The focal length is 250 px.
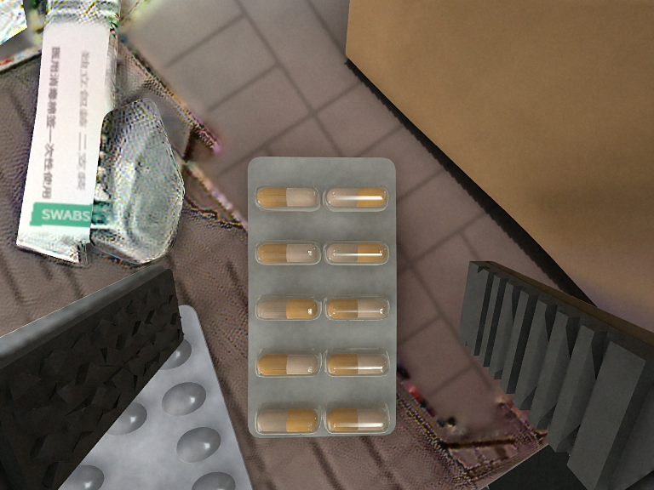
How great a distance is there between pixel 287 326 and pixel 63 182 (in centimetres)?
9.6

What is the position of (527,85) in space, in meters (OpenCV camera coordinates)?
(0.044, -0.035, 0.055)

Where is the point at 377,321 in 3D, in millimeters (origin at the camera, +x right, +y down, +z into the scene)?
(19, 29, 92)

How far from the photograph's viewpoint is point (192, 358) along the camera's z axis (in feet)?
0.299

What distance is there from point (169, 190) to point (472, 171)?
0.109 m

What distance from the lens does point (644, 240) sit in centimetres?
6.1

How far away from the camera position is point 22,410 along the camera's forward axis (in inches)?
1.29

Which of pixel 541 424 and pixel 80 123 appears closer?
pixel 541 424

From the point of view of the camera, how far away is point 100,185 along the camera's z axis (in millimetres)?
87

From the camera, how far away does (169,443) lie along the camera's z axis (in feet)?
0.300

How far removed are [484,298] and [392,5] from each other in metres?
0.078

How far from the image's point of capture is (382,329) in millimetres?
92

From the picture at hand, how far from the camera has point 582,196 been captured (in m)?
0.065

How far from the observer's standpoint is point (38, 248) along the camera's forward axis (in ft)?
0.297

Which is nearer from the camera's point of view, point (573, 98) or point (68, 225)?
point (573, 98)

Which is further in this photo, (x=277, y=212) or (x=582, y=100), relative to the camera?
(x=277, y=212)

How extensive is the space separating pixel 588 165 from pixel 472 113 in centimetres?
3.0
